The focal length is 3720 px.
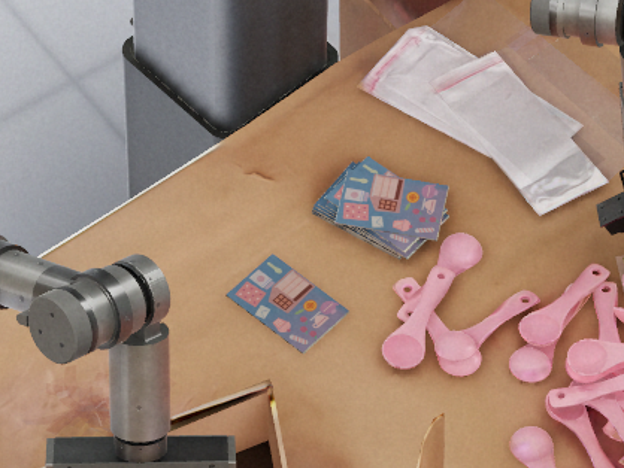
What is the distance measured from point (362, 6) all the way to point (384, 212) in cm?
85.8

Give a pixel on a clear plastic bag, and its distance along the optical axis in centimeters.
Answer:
(503, 117), 337.4 centimeters

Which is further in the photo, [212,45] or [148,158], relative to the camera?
[148,158]

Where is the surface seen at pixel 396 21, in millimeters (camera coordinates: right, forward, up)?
(97, 4261, 244)

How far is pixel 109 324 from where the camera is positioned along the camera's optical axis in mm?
2842

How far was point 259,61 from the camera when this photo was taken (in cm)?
352.0

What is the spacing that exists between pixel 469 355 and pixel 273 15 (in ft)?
1.478

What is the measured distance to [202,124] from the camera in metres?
3.569

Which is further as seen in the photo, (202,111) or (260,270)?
(202,111)

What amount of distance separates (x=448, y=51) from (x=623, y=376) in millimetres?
411

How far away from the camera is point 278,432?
3.064 m

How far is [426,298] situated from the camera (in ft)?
10.665

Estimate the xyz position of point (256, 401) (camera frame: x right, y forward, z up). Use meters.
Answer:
(-0.047, 3.098, -0.140)

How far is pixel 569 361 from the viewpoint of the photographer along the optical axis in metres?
3.171

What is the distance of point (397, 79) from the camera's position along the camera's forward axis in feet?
11.167

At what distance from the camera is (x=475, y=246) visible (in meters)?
3.287

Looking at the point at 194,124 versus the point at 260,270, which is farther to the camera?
the point at 194,124

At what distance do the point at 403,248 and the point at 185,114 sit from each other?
38.8 centimetres
